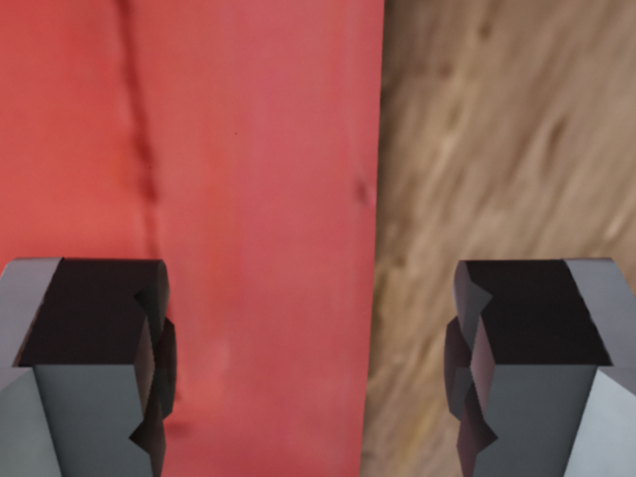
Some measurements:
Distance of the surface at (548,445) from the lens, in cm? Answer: 7.0
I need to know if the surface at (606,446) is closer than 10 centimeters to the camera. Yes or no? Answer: yes
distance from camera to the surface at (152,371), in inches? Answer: 2.8
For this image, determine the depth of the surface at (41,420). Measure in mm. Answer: 65
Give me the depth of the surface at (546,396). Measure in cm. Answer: 6.6
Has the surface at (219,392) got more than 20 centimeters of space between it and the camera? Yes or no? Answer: no
